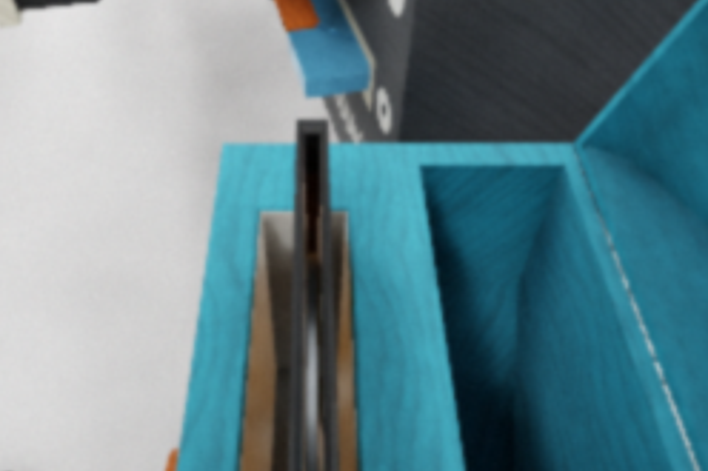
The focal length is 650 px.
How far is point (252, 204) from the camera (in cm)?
18.8
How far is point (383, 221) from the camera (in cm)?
18.4
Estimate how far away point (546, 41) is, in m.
0.250
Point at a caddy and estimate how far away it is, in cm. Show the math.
Location: (332, 52)
Endpoints: (288, 31), (342, 11)
Size in pixels = √((342 - 288)² + (31 - 11)²) = 58 px
True size ≈ 3.0 cm
Distance = focal length · true size / size in pixels = 650 · 3.0 / 58 = 33.6 cm
